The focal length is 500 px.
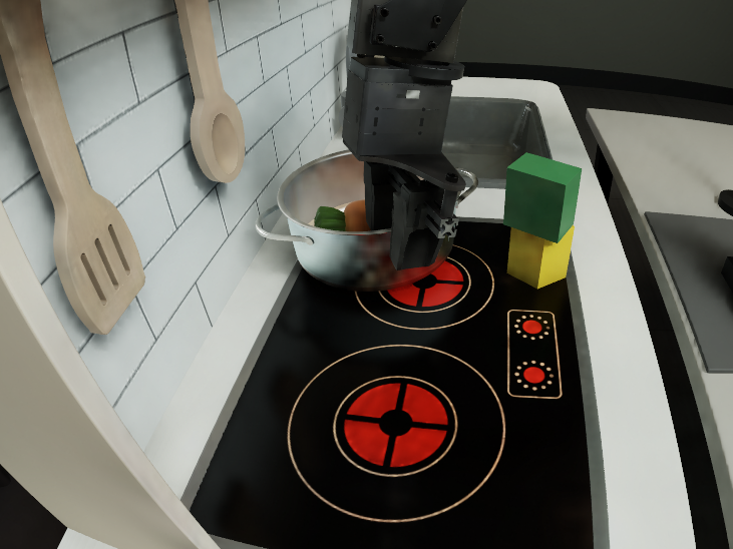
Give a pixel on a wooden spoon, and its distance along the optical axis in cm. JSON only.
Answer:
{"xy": [227, 142], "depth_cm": 27.4}

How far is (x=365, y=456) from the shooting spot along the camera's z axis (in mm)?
225

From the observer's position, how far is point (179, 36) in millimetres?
245

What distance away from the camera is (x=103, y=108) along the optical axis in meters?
0.20

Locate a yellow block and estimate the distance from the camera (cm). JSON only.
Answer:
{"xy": [538, 272], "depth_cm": 30.0}

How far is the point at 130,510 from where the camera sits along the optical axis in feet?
0.46

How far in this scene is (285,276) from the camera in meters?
0.35

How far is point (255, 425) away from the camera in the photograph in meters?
0.24

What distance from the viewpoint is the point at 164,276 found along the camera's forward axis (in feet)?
0.85

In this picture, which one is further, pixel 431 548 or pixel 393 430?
pixel 393 430

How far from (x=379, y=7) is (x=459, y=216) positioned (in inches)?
8.44

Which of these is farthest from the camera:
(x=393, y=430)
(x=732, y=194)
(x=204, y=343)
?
(x=732, y=194)

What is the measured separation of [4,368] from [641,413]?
26.8 centimetres

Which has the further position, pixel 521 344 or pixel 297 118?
pixel 297 118

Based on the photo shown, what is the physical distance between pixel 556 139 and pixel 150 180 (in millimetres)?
417

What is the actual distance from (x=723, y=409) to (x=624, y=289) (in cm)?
18.0

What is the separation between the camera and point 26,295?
0.08 metres

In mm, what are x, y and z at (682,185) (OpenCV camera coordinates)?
(477, -136, 649)

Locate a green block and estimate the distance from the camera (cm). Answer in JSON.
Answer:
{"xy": [533, 203], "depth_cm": 27.3}

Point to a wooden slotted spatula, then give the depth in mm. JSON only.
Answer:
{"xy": [88, 221], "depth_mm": 169}

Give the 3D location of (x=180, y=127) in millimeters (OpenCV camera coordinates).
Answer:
(-104, -82, 260)
